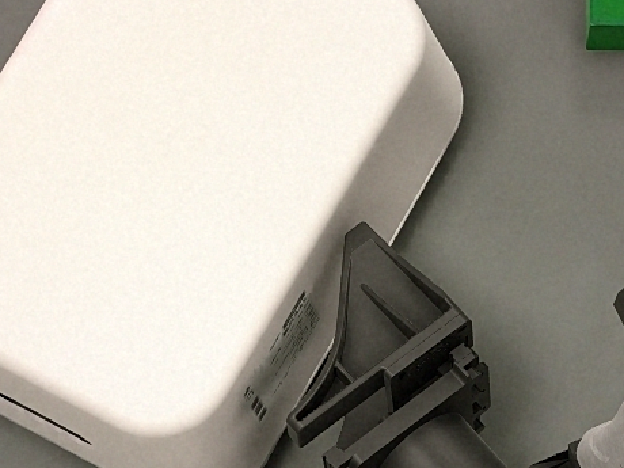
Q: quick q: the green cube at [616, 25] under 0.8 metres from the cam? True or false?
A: False.
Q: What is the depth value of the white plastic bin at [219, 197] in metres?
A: 1.55 metres.
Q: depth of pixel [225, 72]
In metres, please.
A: 1.57 metres.
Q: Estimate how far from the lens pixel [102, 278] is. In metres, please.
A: 1.54 metres.
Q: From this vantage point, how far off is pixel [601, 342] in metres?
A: 1.63 metres.
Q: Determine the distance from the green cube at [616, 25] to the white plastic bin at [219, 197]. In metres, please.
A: 0.24 metres.
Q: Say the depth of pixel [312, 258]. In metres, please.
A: 1.55 metres.
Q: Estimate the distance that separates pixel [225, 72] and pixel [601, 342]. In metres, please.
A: 0.24 metres.
